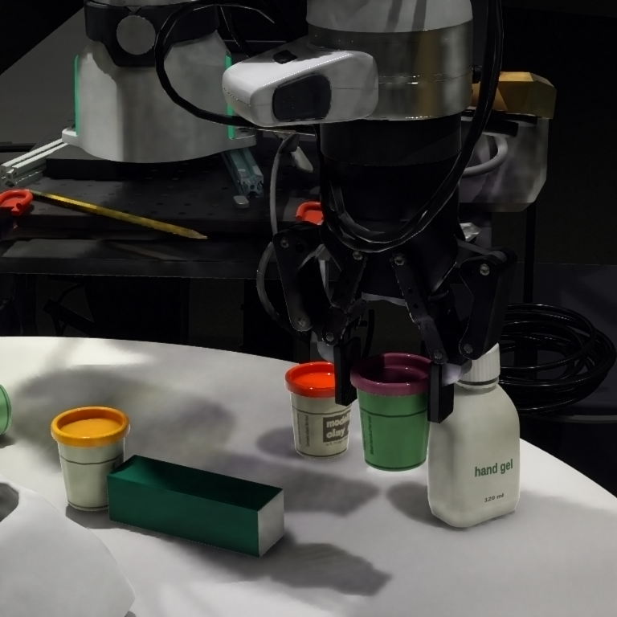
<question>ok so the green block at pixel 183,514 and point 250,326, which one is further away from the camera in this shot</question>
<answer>Point 250,326 is the more distant one.</answer>
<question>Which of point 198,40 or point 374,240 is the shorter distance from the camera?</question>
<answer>Going with point 374,240.</answer>
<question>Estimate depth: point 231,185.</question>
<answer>1.46 metres from the camera.</answer>
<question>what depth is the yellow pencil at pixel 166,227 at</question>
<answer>I'd say 1.34 metres.</answer>
